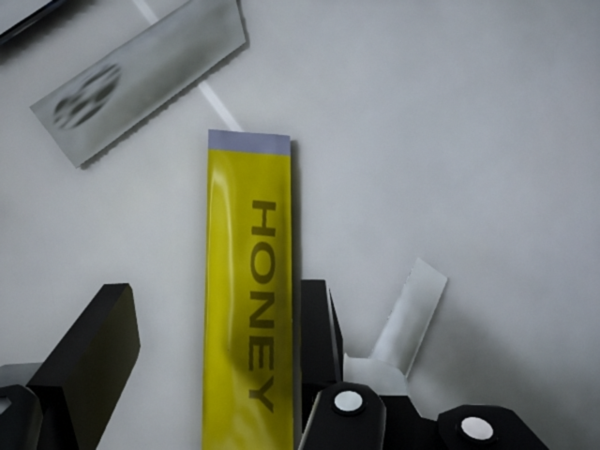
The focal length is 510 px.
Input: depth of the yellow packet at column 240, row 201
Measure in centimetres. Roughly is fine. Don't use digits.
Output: Sixteen centimetres.
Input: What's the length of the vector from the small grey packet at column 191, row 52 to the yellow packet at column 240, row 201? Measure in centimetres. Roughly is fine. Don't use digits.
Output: Five centimetres.
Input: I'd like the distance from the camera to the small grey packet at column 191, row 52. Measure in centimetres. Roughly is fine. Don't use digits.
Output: Sixteen centimetres.
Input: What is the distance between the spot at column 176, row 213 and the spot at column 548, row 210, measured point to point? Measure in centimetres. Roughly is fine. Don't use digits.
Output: Twelve centimetres.
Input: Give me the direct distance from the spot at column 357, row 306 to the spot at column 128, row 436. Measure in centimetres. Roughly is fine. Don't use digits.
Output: Eight centimetres.
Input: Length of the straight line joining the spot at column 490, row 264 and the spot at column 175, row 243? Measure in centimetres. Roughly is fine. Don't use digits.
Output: Ten centimetres.
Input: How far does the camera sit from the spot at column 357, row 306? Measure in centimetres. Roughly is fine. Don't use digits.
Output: Sixteen centimetres.
